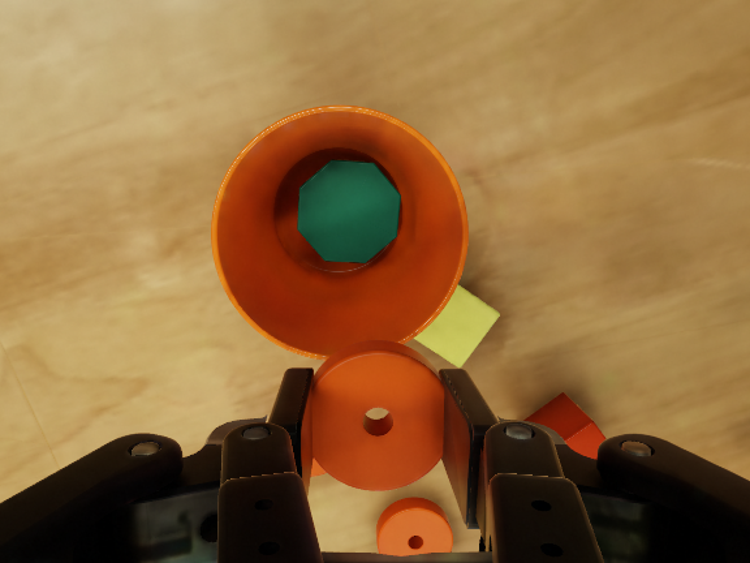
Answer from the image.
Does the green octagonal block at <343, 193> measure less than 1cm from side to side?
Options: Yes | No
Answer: No
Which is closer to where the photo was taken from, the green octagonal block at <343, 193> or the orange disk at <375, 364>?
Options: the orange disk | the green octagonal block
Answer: the orange disk
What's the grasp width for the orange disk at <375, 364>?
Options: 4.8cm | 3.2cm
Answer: 3.2cm
